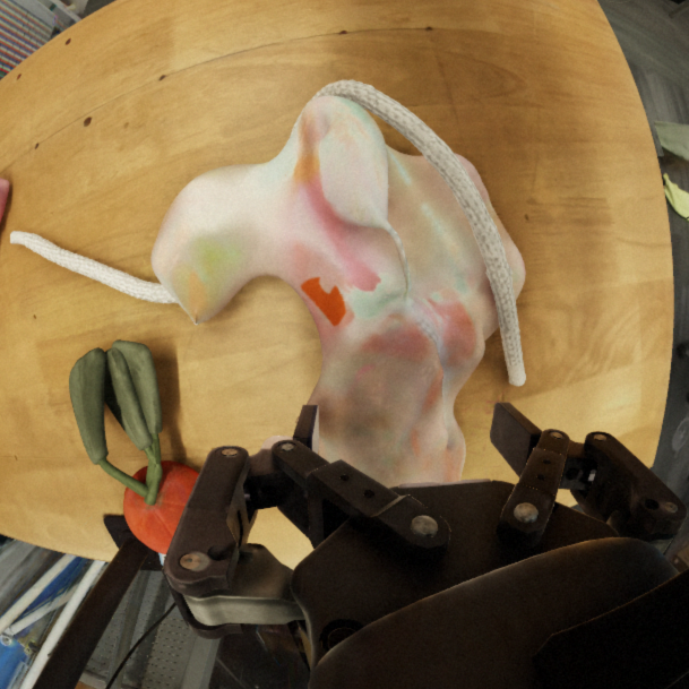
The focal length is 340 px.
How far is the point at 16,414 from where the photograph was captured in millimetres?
244

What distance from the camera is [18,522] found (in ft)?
0.929

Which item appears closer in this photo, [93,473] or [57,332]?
[57,332]

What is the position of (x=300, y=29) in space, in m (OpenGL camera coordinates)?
(-0.035, 0.237, -0.179)

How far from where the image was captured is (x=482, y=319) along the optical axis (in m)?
0.191

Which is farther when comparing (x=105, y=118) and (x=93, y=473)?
(x=93, y=473)

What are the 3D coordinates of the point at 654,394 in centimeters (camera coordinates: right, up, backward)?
(32.2, -5.4, -24.9)

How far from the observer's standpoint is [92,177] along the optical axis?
0.199 m

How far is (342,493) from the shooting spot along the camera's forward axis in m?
0.080

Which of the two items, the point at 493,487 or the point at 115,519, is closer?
the point at 493,487

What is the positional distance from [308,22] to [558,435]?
12.13 inches

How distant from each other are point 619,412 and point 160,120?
0.473 meters

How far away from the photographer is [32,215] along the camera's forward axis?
0.663 ft

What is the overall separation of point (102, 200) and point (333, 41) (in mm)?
214

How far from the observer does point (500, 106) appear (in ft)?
0.636

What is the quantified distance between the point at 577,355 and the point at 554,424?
0.063 meters

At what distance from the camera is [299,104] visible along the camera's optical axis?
19.5 centimetres
